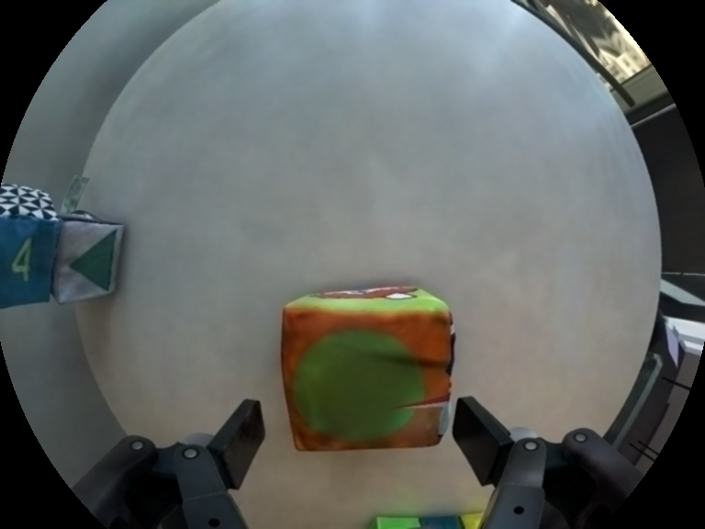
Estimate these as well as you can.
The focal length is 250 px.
- the picture cube at [359, 359] further from lens than the spot at pixel [323, 507]
(Y/N)
- N
- Depth reading at the spot at pixel [188, 210]? Reply in plain English.
- Roughly 18.0cm from the viewpoint.
- Need the closer of the spot at pixel [293, 414] and the spot at pixel [248, 356] to the camera. Reply in plain English.
- Pretty sure it's the spot at pixel [293, 414].
- Where along the depth axis is the spot at pixel [276, 209], counting from the camera? Reply in plain English.
- 18.0cm from the camera.
